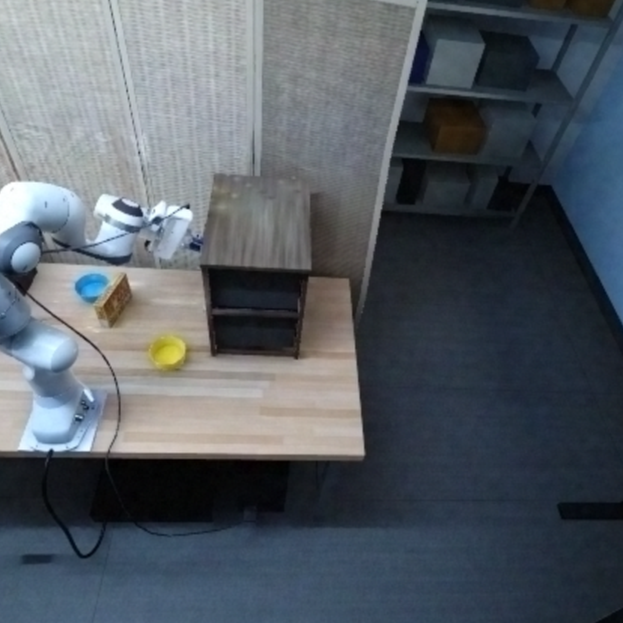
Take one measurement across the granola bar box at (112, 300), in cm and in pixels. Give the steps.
True size ~ 17.8 cm
Edges: (99, 321), (127, 278)
Size in the image = sqrt((127 - 99)**2 + (321 - 278)**2) = 51 px
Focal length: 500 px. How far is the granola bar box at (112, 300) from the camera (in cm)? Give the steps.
Distance = focal length * true size / size in the image = 500 * 17.8 / 51 = 174.5 cm
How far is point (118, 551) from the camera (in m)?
2.034
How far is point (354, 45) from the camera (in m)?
1.376
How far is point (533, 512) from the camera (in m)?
2.332
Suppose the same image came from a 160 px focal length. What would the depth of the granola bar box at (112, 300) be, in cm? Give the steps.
Distance = focal length * true size / size in the image = 160 * 17.8 / 51 = 55.8 cm
